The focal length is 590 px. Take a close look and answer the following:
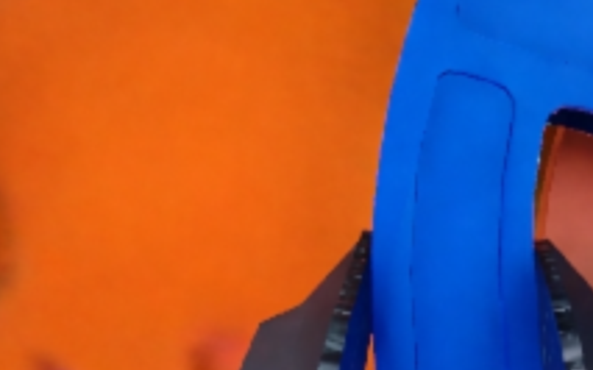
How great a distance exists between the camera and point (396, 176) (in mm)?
108

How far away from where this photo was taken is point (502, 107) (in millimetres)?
108

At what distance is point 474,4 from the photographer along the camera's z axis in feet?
0.36

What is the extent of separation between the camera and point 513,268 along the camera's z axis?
10.3 centimetres

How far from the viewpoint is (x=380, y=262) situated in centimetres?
10.7

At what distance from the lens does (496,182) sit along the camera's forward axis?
106mm

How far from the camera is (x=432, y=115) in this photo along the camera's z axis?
0.359 feet

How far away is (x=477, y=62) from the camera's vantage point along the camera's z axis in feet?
0.35

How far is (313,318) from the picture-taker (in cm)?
9.2
